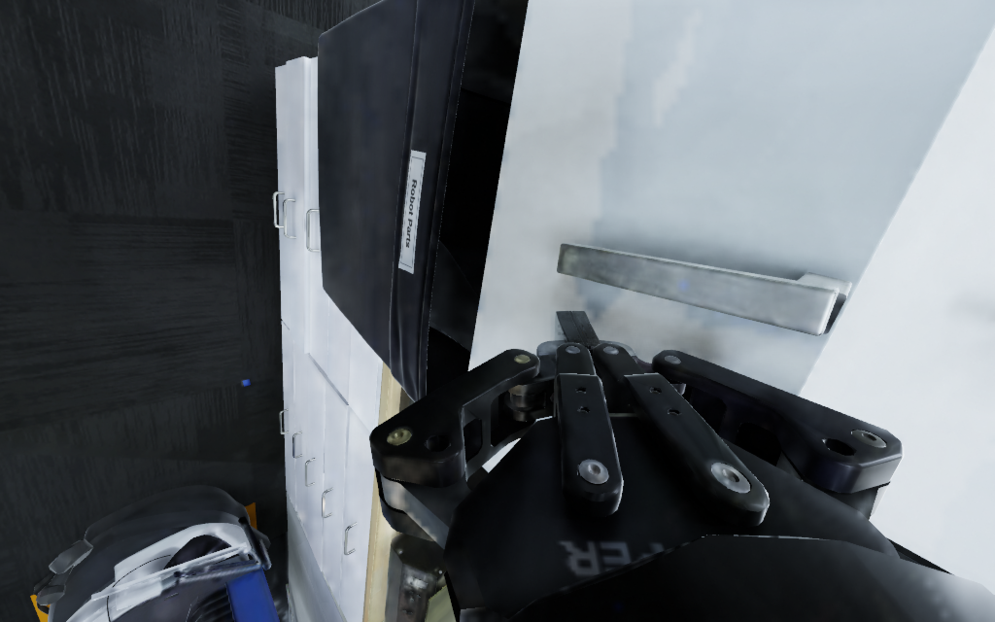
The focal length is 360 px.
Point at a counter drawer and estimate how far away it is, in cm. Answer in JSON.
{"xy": [294, 127], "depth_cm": 91.0}
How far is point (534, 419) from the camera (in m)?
0.12
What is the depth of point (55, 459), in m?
1.06
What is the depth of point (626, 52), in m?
0.15
